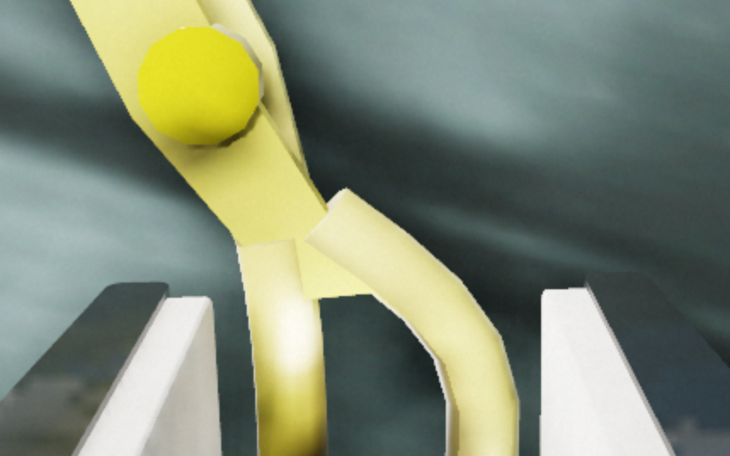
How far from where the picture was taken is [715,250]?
0.10m

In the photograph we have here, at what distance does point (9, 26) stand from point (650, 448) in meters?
0.06

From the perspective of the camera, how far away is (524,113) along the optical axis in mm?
101

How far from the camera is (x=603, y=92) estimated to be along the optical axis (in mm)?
101

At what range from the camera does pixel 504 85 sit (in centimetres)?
10.1

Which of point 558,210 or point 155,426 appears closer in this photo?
point 155,426

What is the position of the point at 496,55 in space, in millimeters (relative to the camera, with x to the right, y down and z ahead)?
(11, -14, 100)

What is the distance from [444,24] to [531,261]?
0.069 ft

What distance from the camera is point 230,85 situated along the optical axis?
0.08 metres

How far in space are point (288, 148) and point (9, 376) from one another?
0.04 metres

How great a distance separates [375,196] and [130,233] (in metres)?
0.02

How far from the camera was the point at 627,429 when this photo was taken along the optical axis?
0.06 meters

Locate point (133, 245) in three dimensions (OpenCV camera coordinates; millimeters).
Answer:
(-19, 1, 104)

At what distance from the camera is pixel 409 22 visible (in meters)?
0.10

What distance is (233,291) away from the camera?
105 mm

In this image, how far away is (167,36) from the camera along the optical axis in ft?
0.27

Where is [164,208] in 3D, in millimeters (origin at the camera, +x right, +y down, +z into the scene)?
(-17, -2, 104)

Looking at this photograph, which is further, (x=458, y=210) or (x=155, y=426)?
(x=458, y=210)

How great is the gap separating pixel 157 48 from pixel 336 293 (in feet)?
0.07

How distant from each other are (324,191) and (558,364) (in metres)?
0.03

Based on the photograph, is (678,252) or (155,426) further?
(678,252)
